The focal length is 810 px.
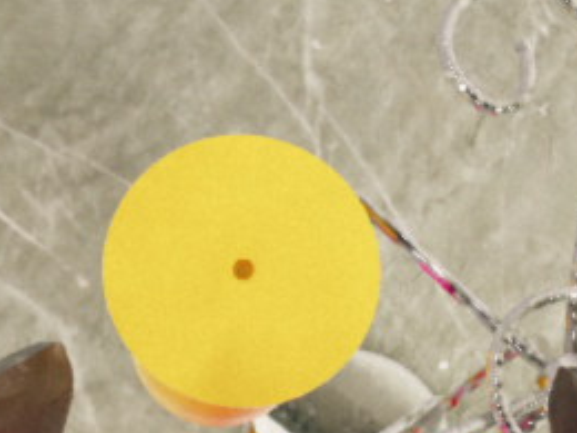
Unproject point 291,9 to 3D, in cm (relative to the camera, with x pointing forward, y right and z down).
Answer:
(65.6, 0.3, -16.2)

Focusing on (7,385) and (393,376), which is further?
(393,376)

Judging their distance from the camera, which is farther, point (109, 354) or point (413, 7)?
point (413, 7)

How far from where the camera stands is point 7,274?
21.57 inches

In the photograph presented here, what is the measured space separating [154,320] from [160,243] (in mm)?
21

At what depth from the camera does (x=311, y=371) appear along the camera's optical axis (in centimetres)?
21.3

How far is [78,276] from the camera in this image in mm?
554

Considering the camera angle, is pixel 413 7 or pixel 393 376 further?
pixel 413 7

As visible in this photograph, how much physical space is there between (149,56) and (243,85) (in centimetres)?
7.3

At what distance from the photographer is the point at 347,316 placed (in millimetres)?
219

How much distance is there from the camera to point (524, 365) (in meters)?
0.578

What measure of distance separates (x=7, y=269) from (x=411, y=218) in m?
0.291

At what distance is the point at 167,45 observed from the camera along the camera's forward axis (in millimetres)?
628

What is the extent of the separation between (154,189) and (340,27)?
0.465 meters

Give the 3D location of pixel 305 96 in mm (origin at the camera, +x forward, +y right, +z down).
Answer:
(630, 13, -91)

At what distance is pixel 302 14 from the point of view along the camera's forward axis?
65.6 cm

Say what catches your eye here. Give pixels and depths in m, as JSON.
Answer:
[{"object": "yellow-orange wine glass", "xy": [256, 267], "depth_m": 0.222}, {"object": "silver wine glass rack", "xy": [329, 431], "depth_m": 0.520}]

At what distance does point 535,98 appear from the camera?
66.0 cm
